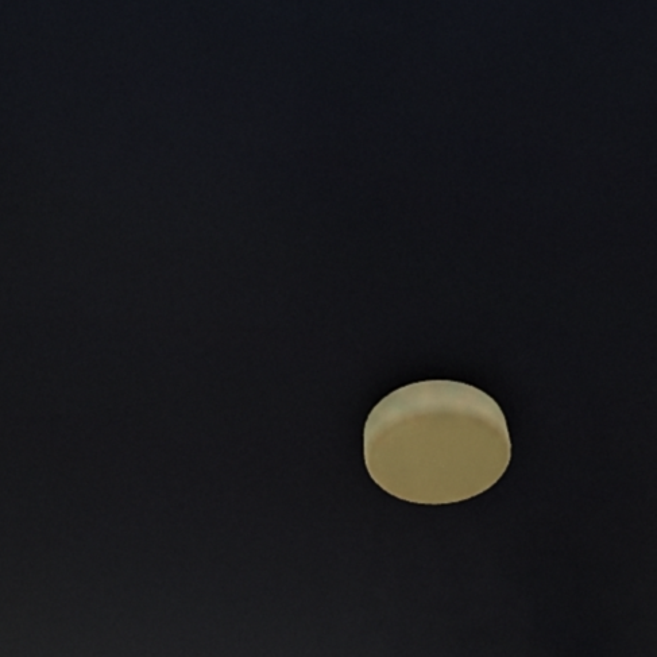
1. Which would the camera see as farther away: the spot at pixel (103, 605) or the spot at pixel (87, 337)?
The spot at pixel (103, 605)
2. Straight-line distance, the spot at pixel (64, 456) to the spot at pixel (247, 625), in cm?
7.2 cm
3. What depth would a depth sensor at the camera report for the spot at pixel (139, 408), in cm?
15.0 cm
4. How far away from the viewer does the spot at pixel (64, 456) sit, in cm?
15.9 cm
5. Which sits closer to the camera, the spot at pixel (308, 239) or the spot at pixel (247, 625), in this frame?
The spot at pixel (308, 239)
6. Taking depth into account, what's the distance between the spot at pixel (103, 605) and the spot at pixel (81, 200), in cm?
11.7 cm
